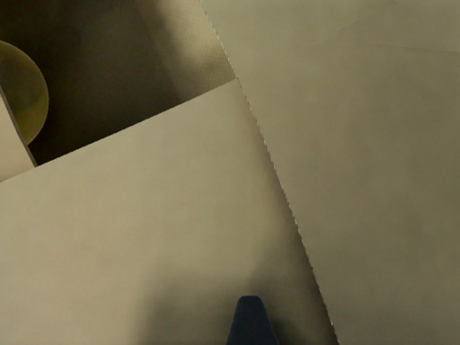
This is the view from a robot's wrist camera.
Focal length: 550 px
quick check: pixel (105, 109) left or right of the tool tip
Left, I think.
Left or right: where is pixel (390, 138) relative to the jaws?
Confirmed: right.
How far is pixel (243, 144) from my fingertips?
Estimated at 4.0 cm.
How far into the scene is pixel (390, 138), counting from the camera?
I'd say 13.2 cm.
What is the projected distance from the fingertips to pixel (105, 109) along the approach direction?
Still 13.4 cm.
